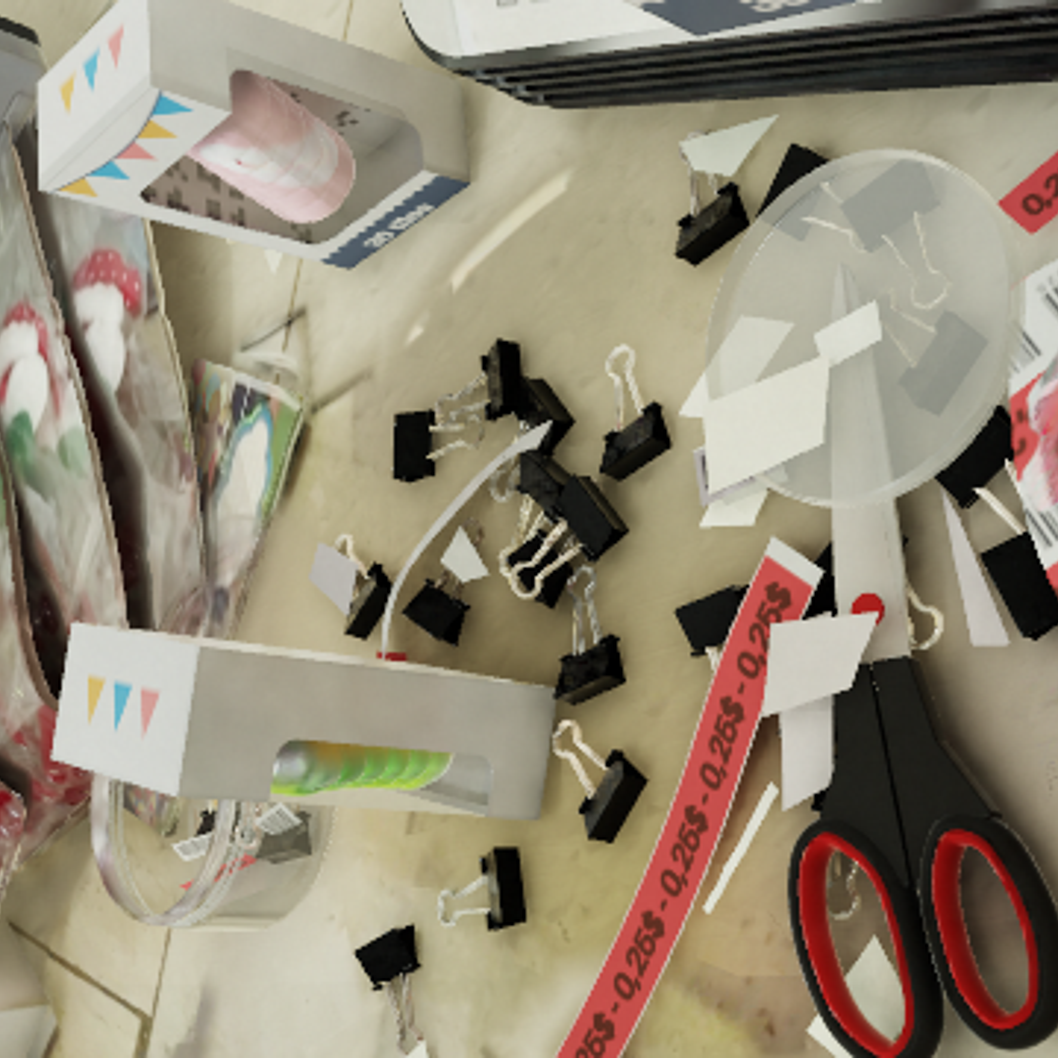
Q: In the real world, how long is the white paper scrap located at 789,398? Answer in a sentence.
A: I'd guess 1.6 inches.
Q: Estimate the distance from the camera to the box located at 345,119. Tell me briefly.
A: Looks like 26.9 inches.
